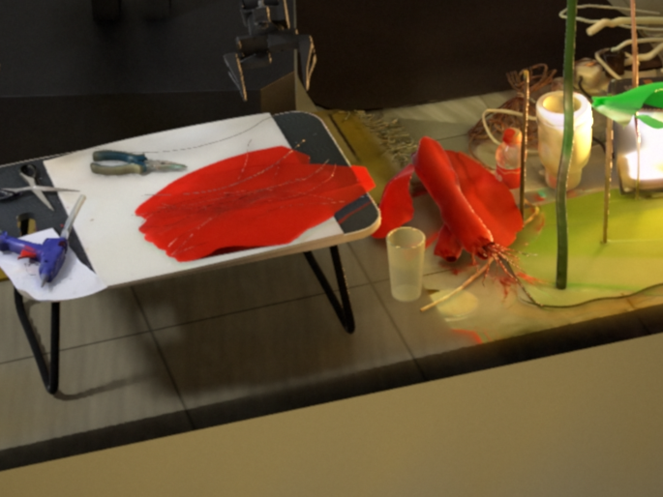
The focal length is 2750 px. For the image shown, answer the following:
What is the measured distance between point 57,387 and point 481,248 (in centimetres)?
79.0

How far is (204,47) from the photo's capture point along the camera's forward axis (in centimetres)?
502.4

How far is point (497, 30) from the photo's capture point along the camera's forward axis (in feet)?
18.086

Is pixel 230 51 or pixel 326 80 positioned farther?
pixel 326 80

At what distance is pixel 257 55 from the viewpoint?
4.581m

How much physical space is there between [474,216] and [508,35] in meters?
0.765

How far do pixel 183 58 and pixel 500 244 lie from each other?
67.5 centimetres

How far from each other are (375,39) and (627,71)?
0.513 m

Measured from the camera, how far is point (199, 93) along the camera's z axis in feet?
16.085

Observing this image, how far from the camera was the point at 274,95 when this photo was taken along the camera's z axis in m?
4.936

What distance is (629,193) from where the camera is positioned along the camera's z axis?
5.006m

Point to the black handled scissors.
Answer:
(9,195)

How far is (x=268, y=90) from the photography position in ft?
16.136

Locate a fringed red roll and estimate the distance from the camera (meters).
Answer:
(453, 201), 4.861 meters

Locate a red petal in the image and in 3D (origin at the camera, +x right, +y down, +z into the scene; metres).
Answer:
[296, 221], at (-0.057, -0.044, 4.491)

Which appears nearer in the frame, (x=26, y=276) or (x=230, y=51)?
(x=26, y=276)

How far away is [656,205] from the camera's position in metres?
4.979

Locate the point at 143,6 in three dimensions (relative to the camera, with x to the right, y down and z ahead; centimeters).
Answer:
(-34.9, -45.0, 510.1)

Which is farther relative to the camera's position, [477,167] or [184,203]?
[477,167]

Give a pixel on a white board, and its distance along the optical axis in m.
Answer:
[103, 229], 4.498 m

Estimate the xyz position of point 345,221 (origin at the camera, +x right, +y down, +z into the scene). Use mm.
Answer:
(22, -44, 4513)
